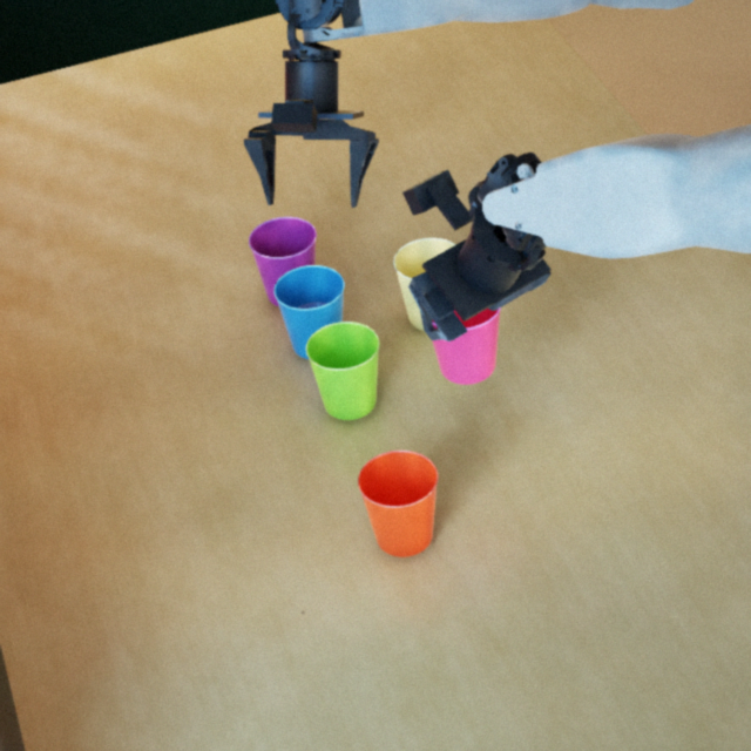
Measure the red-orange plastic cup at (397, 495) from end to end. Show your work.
Real size ≈ 10.0 cm
Edge pixels: (397, 450), (397, 555)
Size in pixels = 555 − 450 = 105 px
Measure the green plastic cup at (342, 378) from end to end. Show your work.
Real size ≈ 10.2 cm
Edge pixels: (342, 321), (342, 419)
Size in pixels = 419 − 321 = 98 px
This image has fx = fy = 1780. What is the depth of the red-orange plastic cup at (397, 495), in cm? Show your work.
Depth = focal length × real size / size in pixels = 1780 × 10.0 / 105 = 169.5 cm
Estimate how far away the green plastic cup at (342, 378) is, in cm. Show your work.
Depth = focal length × real size / size in pixels = 1780 × 10.2 / 98 = 185.3 cm
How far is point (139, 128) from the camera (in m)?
2.319
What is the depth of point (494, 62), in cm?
236.1
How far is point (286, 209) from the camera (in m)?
2.153
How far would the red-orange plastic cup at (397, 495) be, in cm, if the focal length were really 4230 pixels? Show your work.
Depth = focal length × real size / size in pixels = 4230 × 10.0 / 105 = 402.9 cm
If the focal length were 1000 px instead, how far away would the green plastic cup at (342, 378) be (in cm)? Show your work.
Depth = focal length × real size / size in pixels = 1000 × 10.2 / 98 = 104.1 cm
